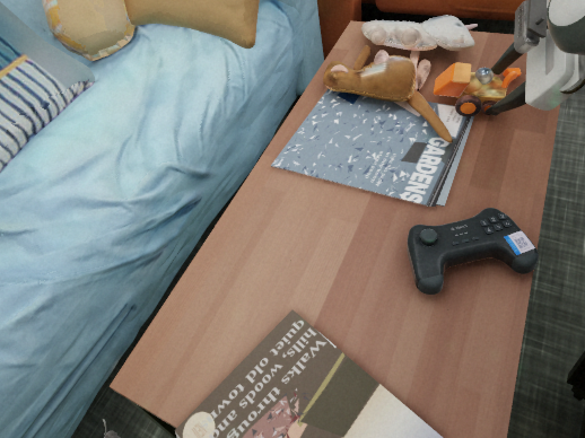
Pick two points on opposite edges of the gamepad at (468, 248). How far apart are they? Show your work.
Real size ≈ 15.2 cm
Opposite edges: (410, 262), (527, 236)
Size in the image = √((527 - 410)² + (262 - 236)²) = 120 px
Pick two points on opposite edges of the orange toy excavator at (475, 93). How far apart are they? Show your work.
Real size ≈ 8.0 cm
Opposite edges: (473, 116), (478, 68)
Size in the image = √((478 - 473)² + (116 - 68)²) = 48 px
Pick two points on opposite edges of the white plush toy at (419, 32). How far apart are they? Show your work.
Real size ≈ 20.5 cm
Opposite edges: (362, 32), (468, 32)
Size in the image = 468 - 362 = 106 px
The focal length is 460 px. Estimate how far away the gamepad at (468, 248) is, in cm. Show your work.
Distance from the camera = focal length · real size / size in the image = 460 · 15.2 / 120 = 58.3 cm
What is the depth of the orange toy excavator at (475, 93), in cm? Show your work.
Distance from the camera = focal length · real size / size in the image = 460 · 8.0 / 48 = 76.7 cm
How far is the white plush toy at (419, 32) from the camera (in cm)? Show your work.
Distance from the camera = focal length · real size / size in the image = 460 · 20.5 / 106 = 89.0 cm
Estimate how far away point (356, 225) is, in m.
0.699
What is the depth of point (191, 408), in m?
0.563
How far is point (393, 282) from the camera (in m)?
0.624
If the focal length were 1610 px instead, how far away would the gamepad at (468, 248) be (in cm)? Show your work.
Distance from the camera = focal length · real size / size in the image = 1610 · 15.2 / 120 = 203.9 cm
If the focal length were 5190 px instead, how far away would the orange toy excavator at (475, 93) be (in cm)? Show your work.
Distance from the camera = focal length · real size / size in the image = 5190 · 8.0 / 48 = 865.0 cm
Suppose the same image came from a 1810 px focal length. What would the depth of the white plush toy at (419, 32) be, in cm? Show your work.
Distance from the camera = focal length · real size / size in the image = 1810 · 20.5 / 106 = 350.0 cm
